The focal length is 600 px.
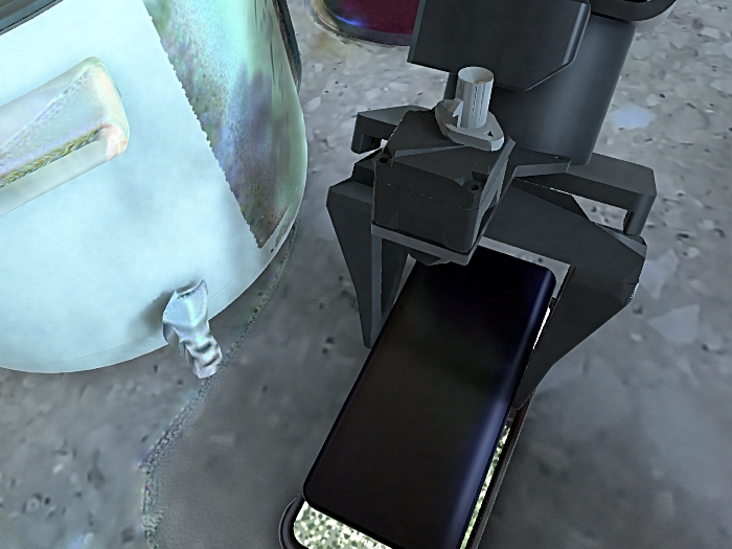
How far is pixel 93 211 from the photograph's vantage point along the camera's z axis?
0.732 feet

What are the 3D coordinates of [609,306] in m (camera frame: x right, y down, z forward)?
(0.078, 0.010, 0.192)

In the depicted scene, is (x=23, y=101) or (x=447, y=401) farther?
(x=447, y=401)

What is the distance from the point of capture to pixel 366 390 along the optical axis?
0.253 m

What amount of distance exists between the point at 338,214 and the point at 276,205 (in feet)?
0.316

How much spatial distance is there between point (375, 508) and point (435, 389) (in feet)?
0.177

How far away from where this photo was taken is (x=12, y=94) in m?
0.178

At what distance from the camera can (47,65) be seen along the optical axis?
0.179 metres

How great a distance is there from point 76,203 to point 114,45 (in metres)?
0.059

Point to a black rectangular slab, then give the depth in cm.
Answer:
(410, 417), 24.6 cm

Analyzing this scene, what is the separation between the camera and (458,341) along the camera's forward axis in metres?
0.262

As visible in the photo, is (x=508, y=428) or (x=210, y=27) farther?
(x=508, y=428)

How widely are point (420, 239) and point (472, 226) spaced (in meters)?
0.014

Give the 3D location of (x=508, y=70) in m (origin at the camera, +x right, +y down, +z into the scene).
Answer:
(0.043, -0.062, 0.180)

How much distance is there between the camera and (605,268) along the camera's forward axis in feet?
0.618

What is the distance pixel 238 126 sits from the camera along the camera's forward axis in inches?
10.16

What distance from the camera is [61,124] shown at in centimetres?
17.3
